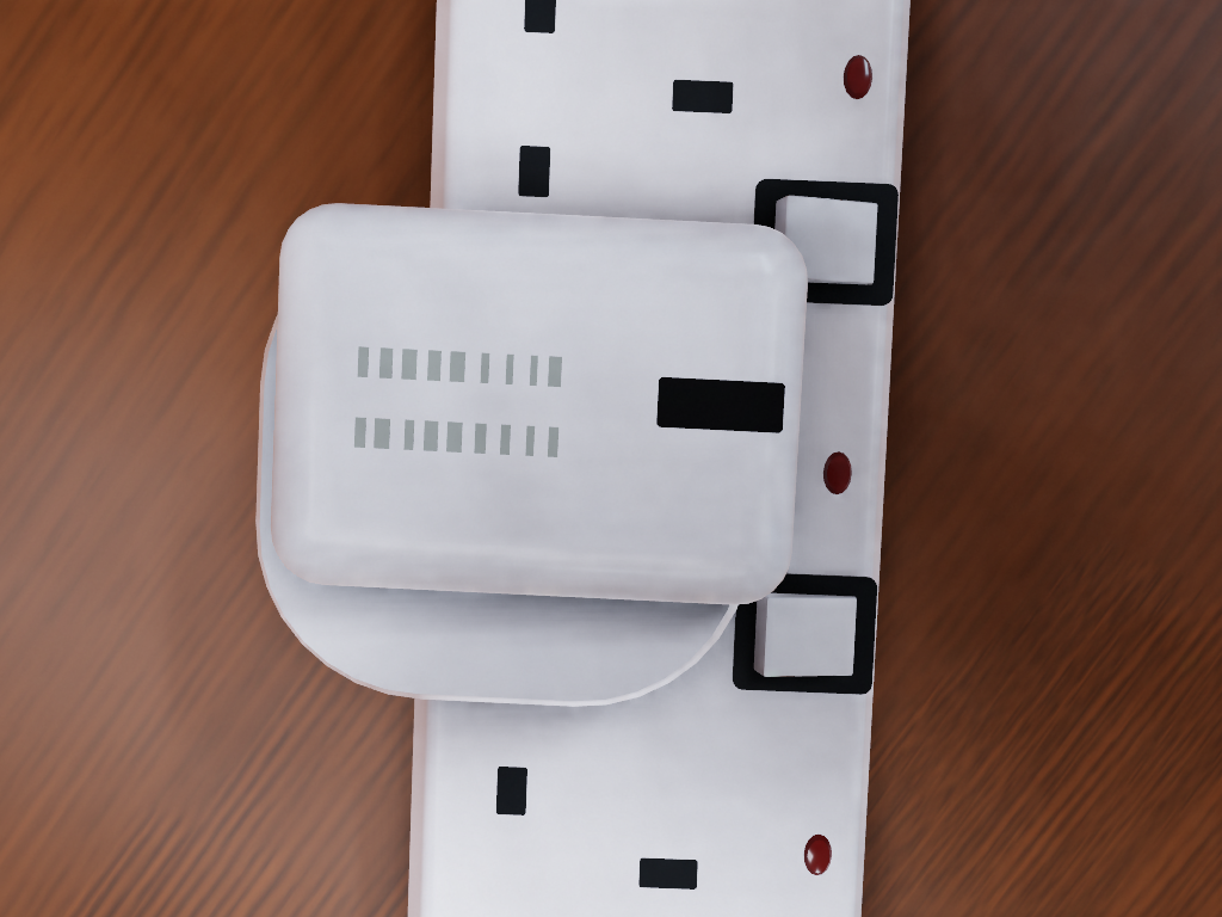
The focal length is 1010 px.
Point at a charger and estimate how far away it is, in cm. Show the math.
Pixel: (463, 549)
Opposite edges: (257, 444), (797, 472)
Apparent size = sqrt((797 - 257)^2 + (472 - 444)^2) = 541 px
Real size: about 5.6 cm
Depth = focal length * real size / apparent size = 1010 * 5.6 / 541 = 10.5 cm
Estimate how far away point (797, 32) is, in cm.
13.7
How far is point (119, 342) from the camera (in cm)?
16.7
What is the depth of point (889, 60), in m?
0.14
